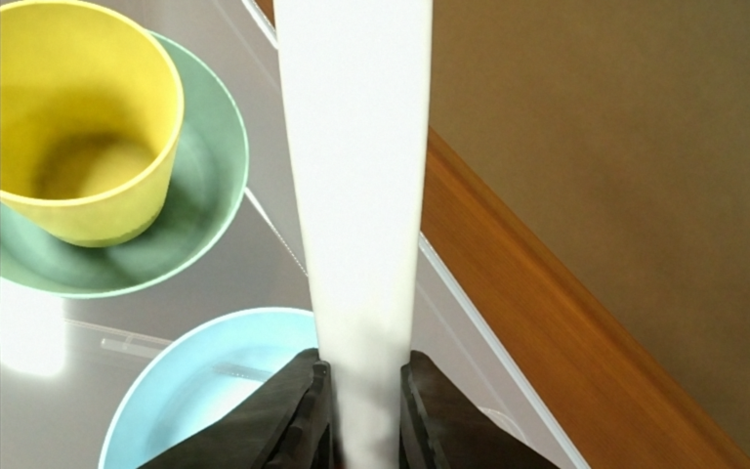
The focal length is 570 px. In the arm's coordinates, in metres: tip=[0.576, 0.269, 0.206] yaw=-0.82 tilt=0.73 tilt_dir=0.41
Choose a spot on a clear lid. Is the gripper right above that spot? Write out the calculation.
Clear lid: at (115, 344)
Going straight down, the gripper lands at: (263, 393)
Error right in the picture ≈ -0.064 m
Error up in the picture ≈ 0.020 m
Picture right, in the arm's axes = (cos(yaw), sin(yaw)) = (cos(-0.82), sin(-0.82)) = (0.682, -0.731)
Picture up, in the arm's axes = (-sin(yaw), cos(yaw)) = (0.731, 0.682)
Move = error right × picture right + error up × picture up = -0.064 × (0.682, -0.731) + 0.020 × (0.731, 0.682) = (-0.029, 0.060) m
New position = tip + move = (0.576, 0.269) + (-0.029, 0.060) = (0.547, 0.329) m
Distance to move = √((-0.029)² + 0.060²) = 0.067 m
Lined up (within 0.02 m)? 0.067 ≥ 0.02, so no
